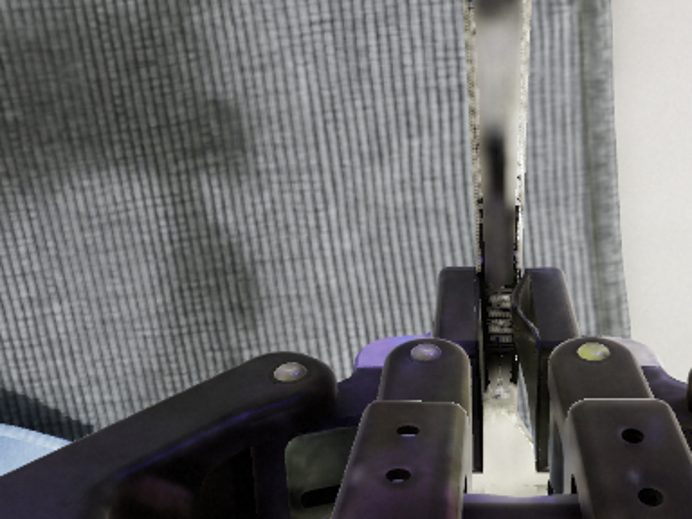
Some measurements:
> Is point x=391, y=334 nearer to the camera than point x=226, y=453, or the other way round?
Point x=226, y=453.
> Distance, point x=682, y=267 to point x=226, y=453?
17.9cm.
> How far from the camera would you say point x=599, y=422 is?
10.5cm.
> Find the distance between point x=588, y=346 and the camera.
13.3cm.
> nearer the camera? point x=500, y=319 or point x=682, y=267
Point x=500, y=319.
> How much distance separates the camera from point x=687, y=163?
25.3cm.
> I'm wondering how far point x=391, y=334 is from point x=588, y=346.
14.9cm.
